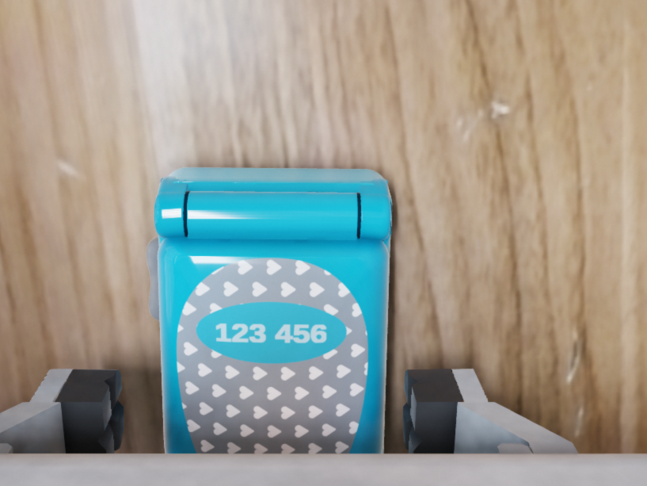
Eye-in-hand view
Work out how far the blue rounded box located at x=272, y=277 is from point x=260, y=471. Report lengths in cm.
5.2 centimetres
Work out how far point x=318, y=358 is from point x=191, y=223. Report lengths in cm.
3.9 centimetres
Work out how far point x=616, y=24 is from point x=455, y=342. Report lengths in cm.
8.2 centimetres
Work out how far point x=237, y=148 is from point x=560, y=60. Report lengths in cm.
7.5 centimetres
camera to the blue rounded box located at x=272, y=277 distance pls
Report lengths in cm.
16.9 centimetres
